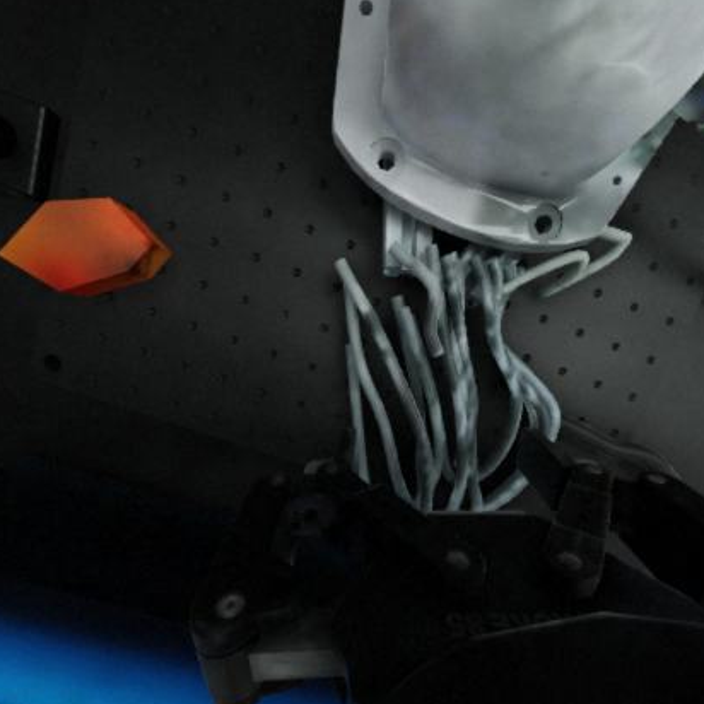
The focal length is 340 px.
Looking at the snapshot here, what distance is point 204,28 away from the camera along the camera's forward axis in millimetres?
225

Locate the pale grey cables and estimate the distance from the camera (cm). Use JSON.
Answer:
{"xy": [522, 378], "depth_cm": 18.6}

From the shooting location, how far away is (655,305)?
0.679 feet

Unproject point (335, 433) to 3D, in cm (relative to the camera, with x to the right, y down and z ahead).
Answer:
(-0.9, 6.0, 21.4)

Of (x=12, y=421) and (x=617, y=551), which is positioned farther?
(x=12, y=421)

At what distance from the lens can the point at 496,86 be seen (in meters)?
0.129

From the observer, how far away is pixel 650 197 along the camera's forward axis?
0.688 ft

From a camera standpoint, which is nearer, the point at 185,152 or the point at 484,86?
the point at 484,86

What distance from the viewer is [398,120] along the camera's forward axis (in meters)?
0.165

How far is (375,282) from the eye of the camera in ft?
0.709

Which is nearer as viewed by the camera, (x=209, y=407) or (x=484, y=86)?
(x=484, y=86)

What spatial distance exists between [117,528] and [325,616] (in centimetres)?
18.2

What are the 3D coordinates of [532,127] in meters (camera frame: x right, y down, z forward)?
(0.066, -0.074, 0.134)

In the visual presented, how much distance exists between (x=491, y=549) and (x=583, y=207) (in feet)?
0.541

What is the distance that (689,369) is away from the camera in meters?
0.216

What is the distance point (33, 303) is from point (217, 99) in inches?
6.64

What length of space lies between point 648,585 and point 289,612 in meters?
0.082

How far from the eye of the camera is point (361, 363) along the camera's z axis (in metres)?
0.197
